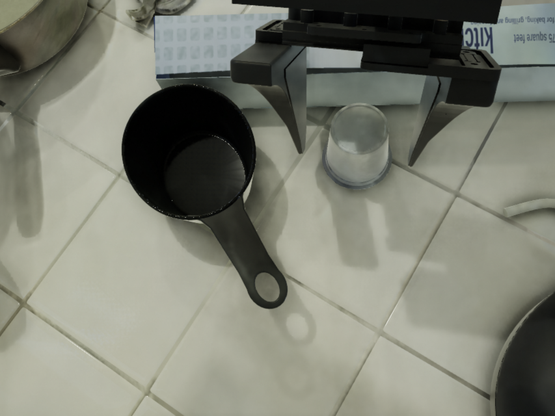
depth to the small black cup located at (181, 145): 39.0 cm
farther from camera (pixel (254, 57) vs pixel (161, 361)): pixel (161, 361)
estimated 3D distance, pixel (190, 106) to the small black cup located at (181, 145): 3.5 cm
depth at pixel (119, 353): 34.7 cm
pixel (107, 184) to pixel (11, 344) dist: 12.9 cm
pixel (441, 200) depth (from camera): 35.7 cm
